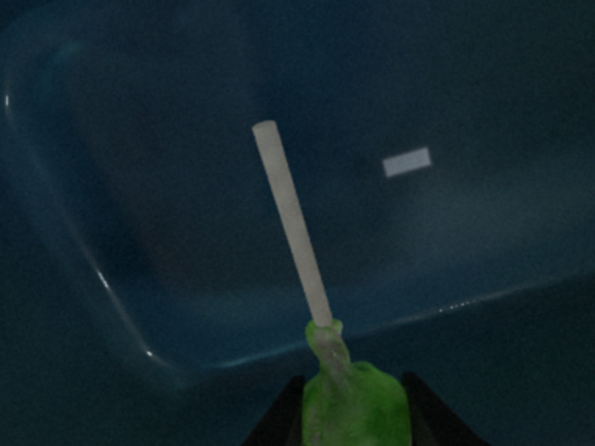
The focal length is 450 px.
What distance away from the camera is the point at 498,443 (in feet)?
0.418

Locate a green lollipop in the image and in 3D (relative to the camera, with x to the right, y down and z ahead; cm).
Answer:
[359, 445], at (1.2, 4.4, 8.7)

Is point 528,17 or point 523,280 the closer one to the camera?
point 528,17

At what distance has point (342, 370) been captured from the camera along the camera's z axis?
8.9 cm

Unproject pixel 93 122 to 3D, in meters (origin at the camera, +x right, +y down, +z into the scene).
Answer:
(-0.065, -0.032, 0.152)

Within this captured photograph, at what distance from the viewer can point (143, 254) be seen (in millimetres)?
168

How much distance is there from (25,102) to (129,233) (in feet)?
0.168

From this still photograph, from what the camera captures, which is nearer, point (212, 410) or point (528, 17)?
point (528, 17)

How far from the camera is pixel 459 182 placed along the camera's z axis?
15.2 centimetres

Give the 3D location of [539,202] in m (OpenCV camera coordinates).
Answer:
(0.085, -0.007, 0.153)

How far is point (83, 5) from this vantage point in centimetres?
13.7

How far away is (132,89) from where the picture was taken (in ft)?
0.483

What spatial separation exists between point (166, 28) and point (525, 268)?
146 mm

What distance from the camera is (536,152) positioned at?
0.481ft

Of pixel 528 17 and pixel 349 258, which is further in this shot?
pixel 349 258

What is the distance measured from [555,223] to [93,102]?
16.0 centimetres

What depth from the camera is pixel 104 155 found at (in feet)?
0.511
